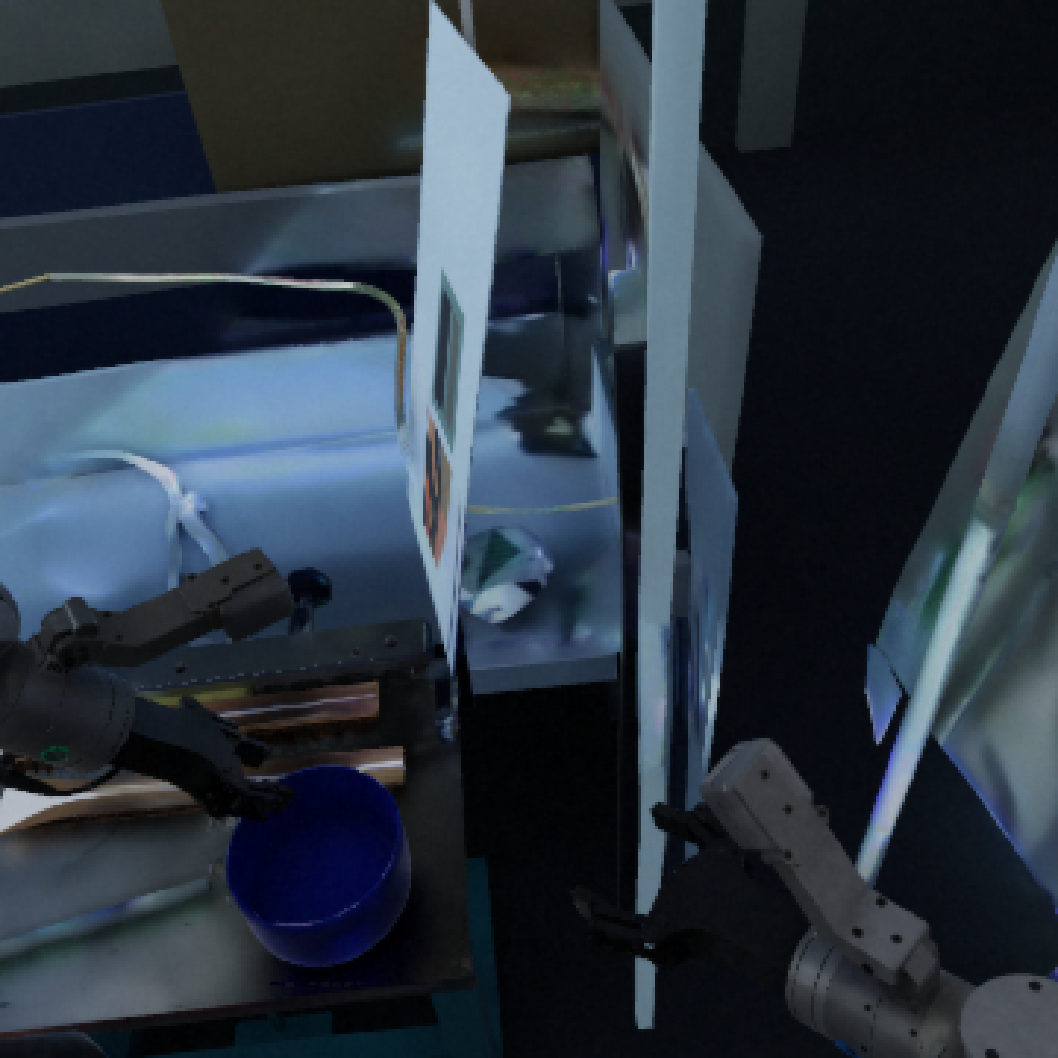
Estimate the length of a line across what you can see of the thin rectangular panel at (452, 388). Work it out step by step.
Actual span ≈ 37.8 cm
Edges: (440, 628), (470, 47)
Span in the image = √((470 − 440)² + (628 − 47)²) = 582 px
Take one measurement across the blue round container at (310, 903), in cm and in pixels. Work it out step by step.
Actual span ≈ 12.8 cm
Edges: (288, 773), (350, 957)
Span in the image = √((350 − 288)² + (957 − 773)²) = 194 px
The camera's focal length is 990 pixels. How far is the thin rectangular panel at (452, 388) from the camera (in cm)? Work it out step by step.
Distance = focal length × actual span ÷ span in the image = 990 × 37.8 ÷ 582 = 64.3 cm
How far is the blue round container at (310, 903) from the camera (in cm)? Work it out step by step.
Distance = focal length × actual span ÷ span in the image = 990 × 12.8 ÷ 194 = 65.3 cm
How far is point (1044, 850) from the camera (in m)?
0.867
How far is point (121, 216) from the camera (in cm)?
119.5
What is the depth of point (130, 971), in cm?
67.1
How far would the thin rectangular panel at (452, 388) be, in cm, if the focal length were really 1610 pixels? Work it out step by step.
Distance = focal length × actual span ÷ span in the image = 1610 × 37.8 ÷ 582 = 104.6 cm
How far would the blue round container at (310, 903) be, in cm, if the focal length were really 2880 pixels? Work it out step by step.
Distance = focal length × actual span ÷ span in the image = 2880 × 12.8 ÷ 194 = 190.0 cm
